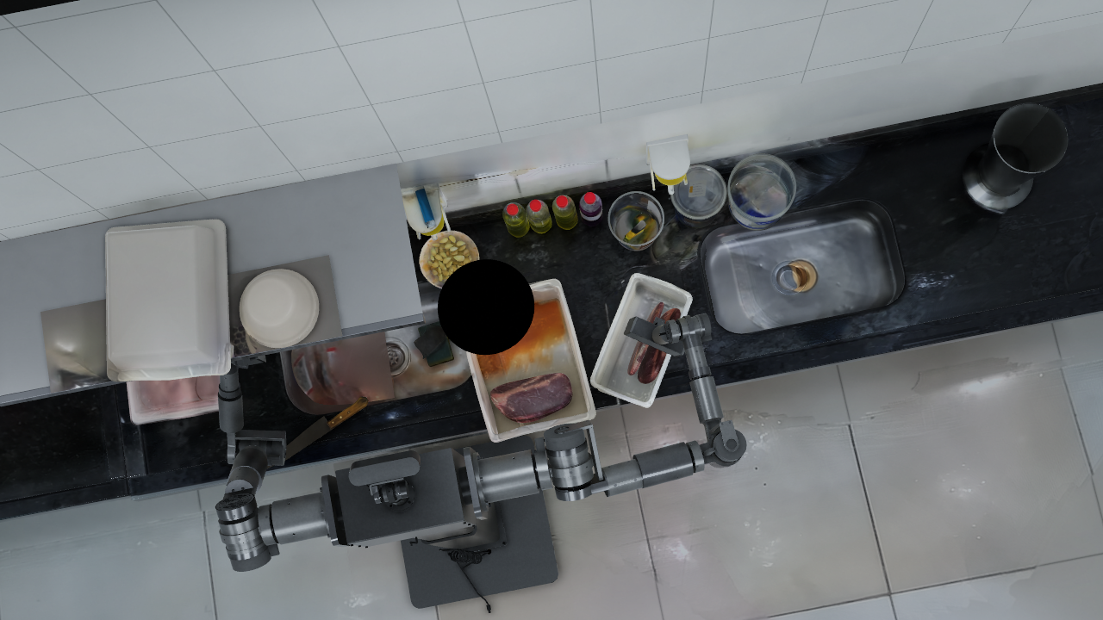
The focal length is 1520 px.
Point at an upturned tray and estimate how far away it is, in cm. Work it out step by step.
Position in the image: (187, 306)
Edges: (163, 223), (169, 379)
Span in the image = sqrt((169 - 163)**2 + (379 - 223)**2) = 156 px
True span ~ 37.6 cm
Depth = focal length * true span / span in the image = 1520 * 37.6 / 156 = 366.4 cm
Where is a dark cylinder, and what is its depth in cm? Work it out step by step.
Position in the image: (1027, 135)
Edges: (991, 134), (1036, 176)
Span in the image = sqrt((1036 - 991)**2 + (176 - 134)**2) = 62 px
True span ~ 15.7 cm
Depth = focal length * true span / span in the image = 1520 * 15.7 / 62 = 384.9 cm
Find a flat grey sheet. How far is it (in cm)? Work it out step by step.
Position in the image: (74, 362)
Edges: (73, 305), (83, 386)
Span in the image = sqrt((83 - 73)**2 + (386 - 305)**2) = 82 px
True span ~ 19.6 cm
Depth = focal length * true span / span in the image = 1520 * 19.6 / 82 = 363.3 cm
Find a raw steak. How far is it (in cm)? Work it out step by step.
Position in the image: (543, 387)
Edges: (495, 406), (572, 388)
Span in the image = sqrt((572 - 495)**2 + (406 - 388)**2) = 79 px
True span ~ 21.0 cm
Depth = focal length * true span / span in the image = 1520 * 21.0 / 79 = 404.1 cm
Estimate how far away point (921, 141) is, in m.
4.197
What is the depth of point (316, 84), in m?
3.025
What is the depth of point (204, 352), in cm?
346.6
